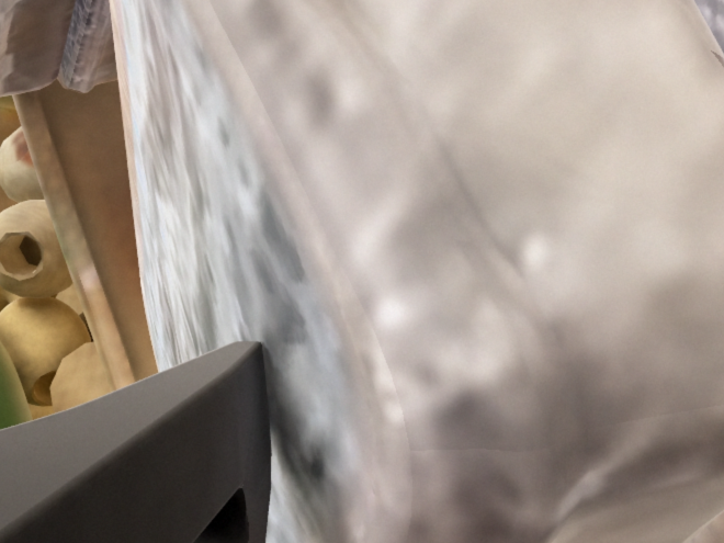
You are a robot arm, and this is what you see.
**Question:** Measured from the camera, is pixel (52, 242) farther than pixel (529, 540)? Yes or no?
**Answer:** Yes.

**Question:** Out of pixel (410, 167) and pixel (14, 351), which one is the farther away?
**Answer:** Pixel (14, 351).

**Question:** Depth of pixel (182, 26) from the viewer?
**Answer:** 10.1 cm.

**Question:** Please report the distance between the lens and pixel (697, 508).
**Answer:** 10.4 cm.

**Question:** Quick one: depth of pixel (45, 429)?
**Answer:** 6.9 cm.

